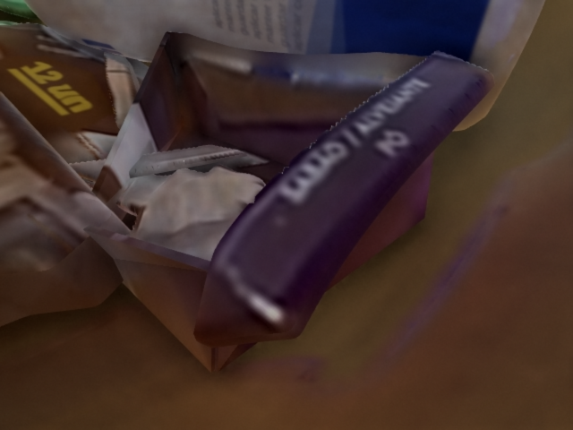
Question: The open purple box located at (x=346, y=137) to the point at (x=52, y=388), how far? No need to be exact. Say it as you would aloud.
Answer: eight centimetres

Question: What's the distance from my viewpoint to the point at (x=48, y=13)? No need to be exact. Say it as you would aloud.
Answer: fifteen centimetres

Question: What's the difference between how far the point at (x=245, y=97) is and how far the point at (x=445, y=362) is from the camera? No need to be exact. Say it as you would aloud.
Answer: seven centimetres

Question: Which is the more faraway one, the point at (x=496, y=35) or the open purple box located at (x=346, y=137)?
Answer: the point at (x=496, y=35)

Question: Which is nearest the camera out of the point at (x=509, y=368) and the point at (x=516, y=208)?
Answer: the point at (x=509, y=368)

